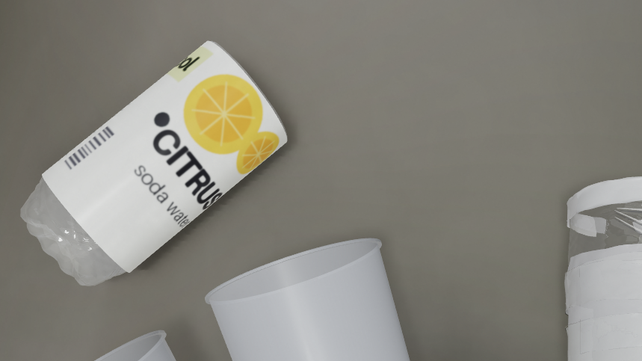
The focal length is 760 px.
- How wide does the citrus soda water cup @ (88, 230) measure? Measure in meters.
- 0.058m
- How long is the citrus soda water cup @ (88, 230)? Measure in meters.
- 0.118m
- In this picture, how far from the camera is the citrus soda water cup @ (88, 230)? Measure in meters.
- 0.329m
